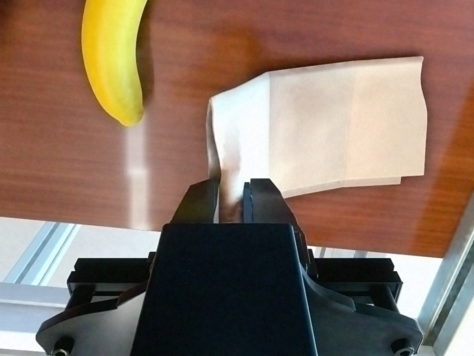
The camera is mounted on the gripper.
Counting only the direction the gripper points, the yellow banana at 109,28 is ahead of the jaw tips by 3.0 cm.
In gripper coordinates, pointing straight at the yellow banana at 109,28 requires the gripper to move up.
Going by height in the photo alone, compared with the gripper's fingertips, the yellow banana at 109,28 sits higher.
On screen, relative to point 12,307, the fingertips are higher.
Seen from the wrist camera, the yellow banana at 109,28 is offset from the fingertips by 4.7 cm to the left.
